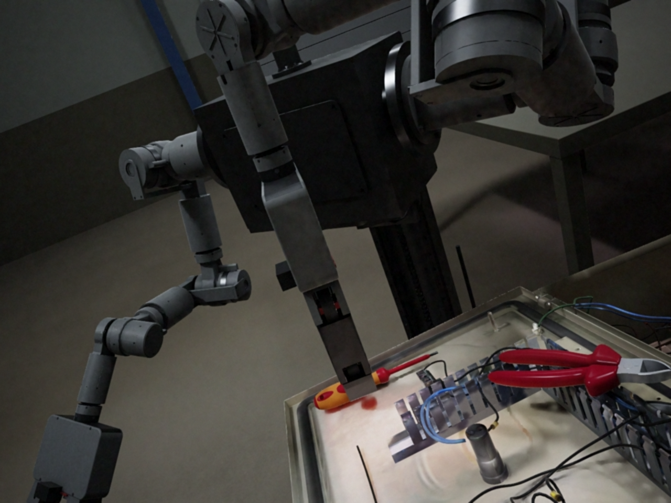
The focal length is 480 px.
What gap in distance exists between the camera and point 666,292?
0.768 m

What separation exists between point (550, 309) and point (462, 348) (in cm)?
13.0

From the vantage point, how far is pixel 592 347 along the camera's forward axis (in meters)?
0.533

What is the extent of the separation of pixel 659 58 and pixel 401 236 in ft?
4.447

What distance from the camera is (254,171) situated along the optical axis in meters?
0.818

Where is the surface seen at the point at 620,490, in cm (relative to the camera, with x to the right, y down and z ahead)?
(22.4, 18.8, 38.1)

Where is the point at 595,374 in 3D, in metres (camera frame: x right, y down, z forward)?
(0.221, 0.105, 0.413)

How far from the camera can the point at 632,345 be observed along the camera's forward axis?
50.7cm

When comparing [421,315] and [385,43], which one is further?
[421,315]

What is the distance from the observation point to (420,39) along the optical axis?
370 millimetres

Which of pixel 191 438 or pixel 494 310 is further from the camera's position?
pixel 191 438

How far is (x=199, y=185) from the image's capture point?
109.1 centimetres

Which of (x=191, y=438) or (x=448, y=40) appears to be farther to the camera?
(x=191, y=438)

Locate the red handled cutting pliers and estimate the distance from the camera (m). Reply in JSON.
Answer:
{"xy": [615, 371], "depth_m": 0.409}

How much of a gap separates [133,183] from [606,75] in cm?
84.7

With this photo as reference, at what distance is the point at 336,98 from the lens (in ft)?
2.229

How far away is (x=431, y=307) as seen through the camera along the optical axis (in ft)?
3.912

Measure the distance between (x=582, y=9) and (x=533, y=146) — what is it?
1010 mm
